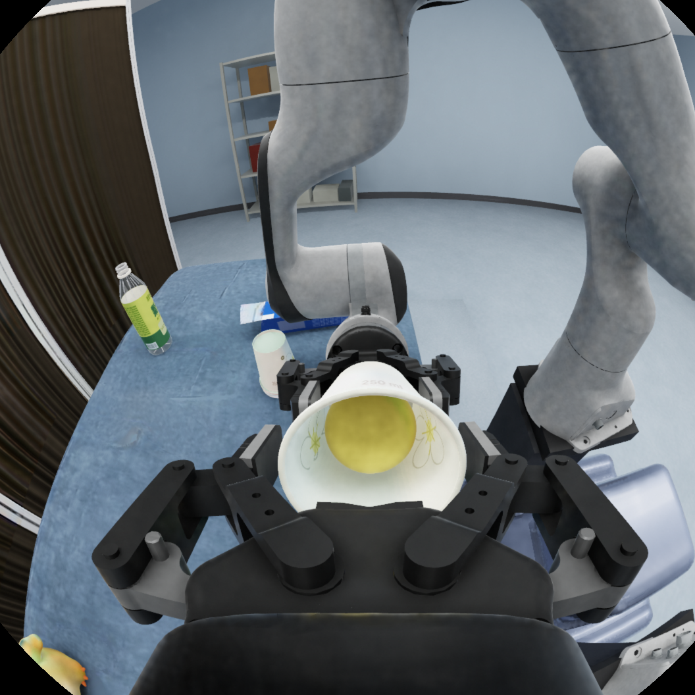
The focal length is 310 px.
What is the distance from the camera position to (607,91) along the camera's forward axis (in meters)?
0.114

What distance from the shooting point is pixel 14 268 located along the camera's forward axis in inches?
18.64

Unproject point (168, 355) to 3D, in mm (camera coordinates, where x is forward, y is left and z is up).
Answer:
(603, 388, -19)

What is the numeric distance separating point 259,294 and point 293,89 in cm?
58.9

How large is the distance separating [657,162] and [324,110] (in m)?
0.265

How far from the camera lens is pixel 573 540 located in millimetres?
59

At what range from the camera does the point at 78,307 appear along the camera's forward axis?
71.4 cm

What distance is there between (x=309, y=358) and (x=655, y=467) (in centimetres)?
64.9

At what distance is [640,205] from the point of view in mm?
175

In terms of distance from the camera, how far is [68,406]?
68.4 cm

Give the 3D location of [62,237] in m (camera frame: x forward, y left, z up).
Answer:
(0.599, 0.828, 0.306)

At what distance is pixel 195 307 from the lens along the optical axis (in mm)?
721

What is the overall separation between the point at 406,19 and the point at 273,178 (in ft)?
0.589

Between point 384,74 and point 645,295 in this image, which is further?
point 645,295

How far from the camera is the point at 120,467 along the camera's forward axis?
1.350 ft

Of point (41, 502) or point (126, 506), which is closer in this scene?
point (126, 506)

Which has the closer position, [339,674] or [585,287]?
[339,674]
